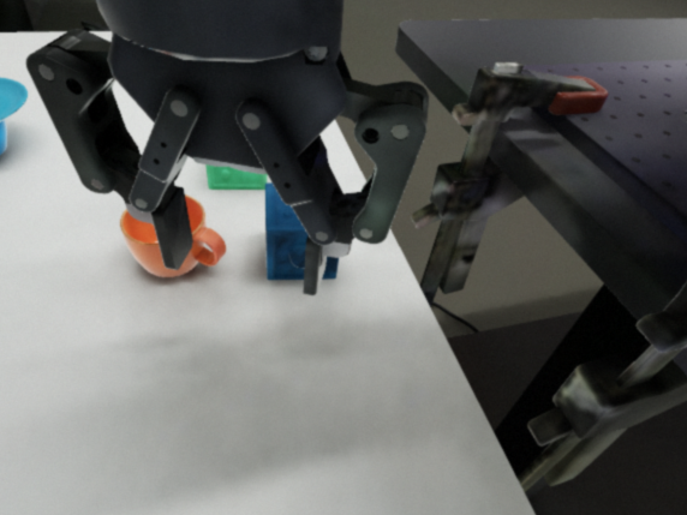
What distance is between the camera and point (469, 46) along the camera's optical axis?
1.462 feet

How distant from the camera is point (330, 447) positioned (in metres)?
0.279

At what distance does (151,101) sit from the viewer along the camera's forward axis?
6.54 inches

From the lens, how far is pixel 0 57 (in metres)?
0.568

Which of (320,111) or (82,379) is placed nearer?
(320,111)

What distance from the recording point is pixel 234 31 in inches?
4.76

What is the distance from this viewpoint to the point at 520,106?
32.3 centimetres

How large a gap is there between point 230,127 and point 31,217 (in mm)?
304

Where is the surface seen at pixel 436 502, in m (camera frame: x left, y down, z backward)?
(-0.051, 0.135, -0.264)

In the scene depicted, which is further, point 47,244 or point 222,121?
point 47,244

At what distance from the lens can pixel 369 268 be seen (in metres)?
0.383

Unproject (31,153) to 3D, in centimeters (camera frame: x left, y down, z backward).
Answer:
(29.6, -9.9, -44.3)

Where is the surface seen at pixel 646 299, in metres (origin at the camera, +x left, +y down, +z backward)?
(-0.157, 0.022, -0.247)

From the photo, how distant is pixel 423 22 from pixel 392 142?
0.386 metres

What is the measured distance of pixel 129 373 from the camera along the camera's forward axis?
0.298 metres

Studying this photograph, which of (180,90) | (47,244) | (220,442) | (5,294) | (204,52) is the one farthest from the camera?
(47,244)

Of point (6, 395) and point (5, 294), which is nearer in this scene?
point (6, 395)

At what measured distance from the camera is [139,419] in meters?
0.279

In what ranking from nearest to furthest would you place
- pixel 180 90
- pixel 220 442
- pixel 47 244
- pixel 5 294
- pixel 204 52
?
1. pixel 204 52
2. pixel 180 90
3. pixel 220 442
4. pixel 5 294
5. pixel 47 244

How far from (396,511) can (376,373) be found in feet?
0.273

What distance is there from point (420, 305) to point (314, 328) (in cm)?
8.5

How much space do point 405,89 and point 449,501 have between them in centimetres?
22.1

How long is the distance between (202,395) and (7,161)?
314 millimetres
